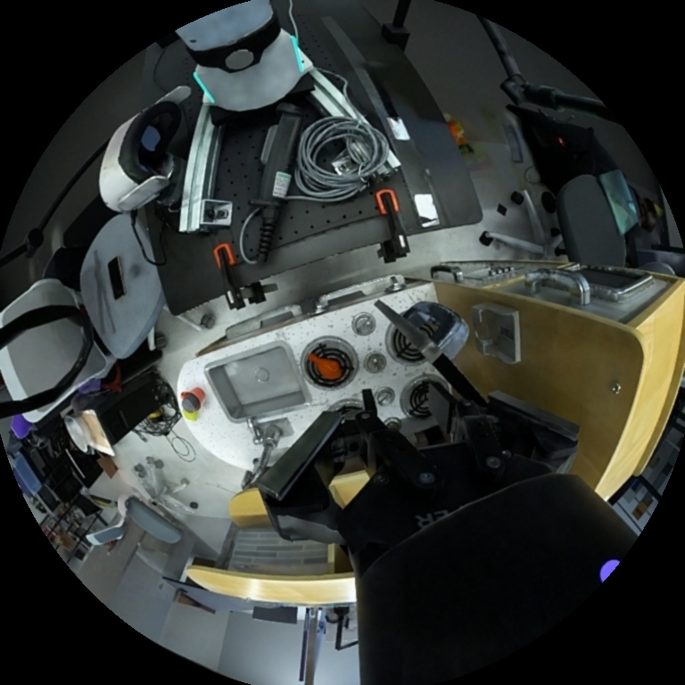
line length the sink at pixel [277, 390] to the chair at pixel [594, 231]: 122 cm
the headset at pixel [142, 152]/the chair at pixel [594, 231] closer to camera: the headset
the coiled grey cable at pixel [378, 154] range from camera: 26 cm
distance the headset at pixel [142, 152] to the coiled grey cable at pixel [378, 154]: 36 cm
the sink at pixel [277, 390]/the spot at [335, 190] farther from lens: the sink at pixel [277, 390]
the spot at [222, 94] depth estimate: 19 cm
